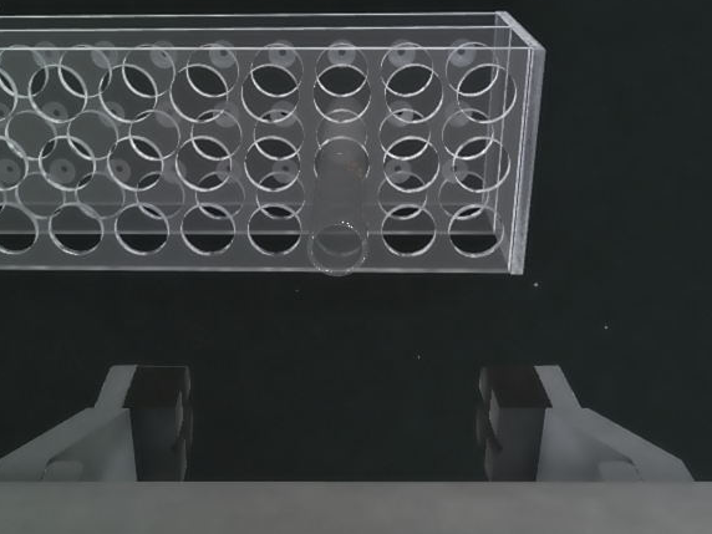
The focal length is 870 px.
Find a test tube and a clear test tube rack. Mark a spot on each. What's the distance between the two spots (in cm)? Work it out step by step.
Test tube: pixel (336, 255), depth ≈ 23.7 cm
Clear test tube rack: pixel (136, 130), depth ≈ 29.7 cm
Difference across the image ≈ 8.0 cm
Depth difference = 29.7 - 23.7 = 6.0 cm
Straight-line distance = √(difference across the image² + depth difference²) = √(8.0² + 6.0²) = 10.0 cm
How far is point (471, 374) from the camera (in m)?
0.419
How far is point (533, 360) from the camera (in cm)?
41.4
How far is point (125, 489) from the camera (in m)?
0.119
